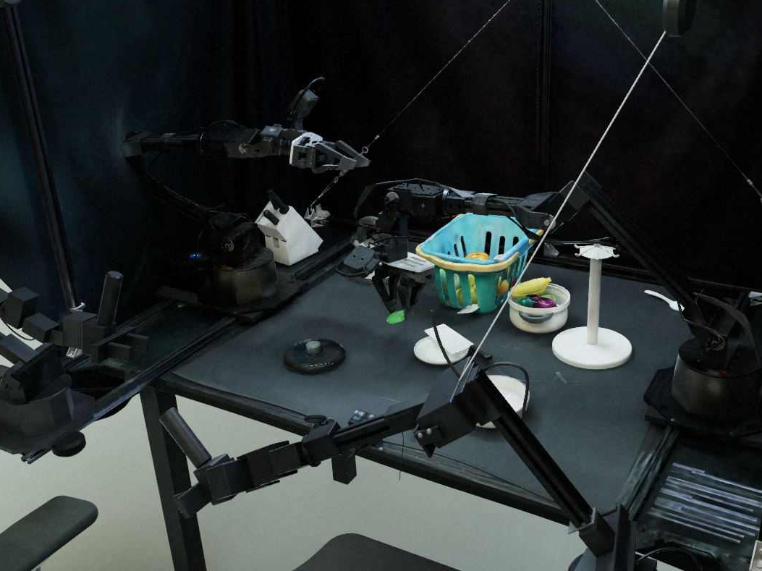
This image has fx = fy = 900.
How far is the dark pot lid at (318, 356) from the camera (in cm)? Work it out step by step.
True size ≈ 11.3 cm
Endpoints: (283, 356), (345, 356)
Apparent size = 345 - 283 = 62 px
Distance = focal length · true size / apparent size = 900 · 11.3 / 62 = 164.0 cm
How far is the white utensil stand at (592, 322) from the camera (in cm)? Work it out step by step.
True size ≈ 21.4 cm
Endpoints: (592, 245), (592, 369)
Apparent size = 369 - 245 = 124 px
Distance = focal length · true size / apparent size = 900 · 21.4 / 124 = 155.3 cm
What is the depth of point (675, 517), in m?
1.199
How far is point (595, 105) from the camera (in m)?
1.780
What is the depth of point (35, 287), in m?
1.591
